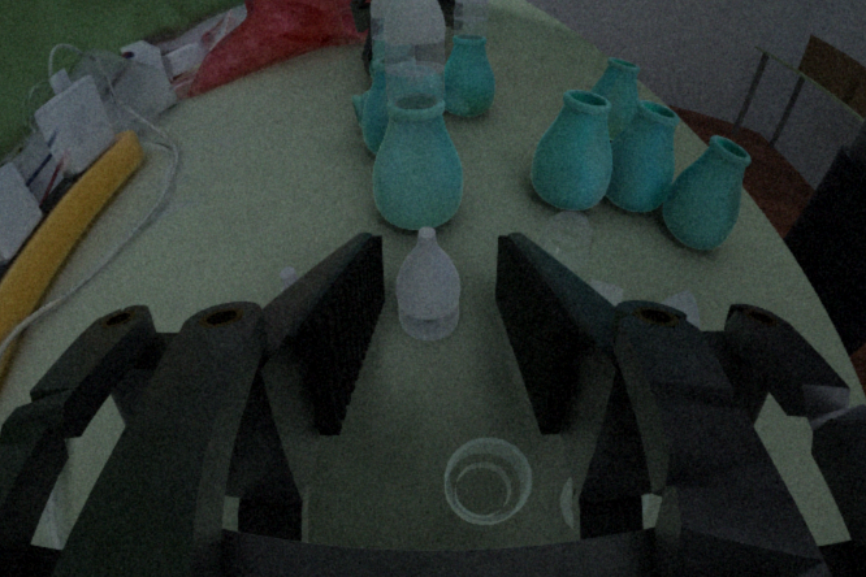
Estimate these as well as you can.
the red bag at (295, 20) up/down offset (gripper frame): Up: 20 cm.
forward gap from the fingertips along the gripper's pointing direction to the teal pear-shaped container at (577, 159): 5 cm.
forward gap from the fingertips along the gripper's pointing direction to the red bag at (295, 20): 29 cm.
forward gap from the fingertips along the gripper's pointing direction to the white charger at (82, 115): 8 cm.
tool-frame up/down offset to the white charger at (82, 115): Up: 10 cm.
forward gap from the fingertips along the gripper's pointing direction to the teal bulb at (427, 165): 3 cm.
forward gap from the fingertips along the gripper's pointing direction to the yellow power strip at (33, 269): 2 cm.
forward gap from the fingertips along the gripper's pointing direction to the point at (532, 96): 19 cm.
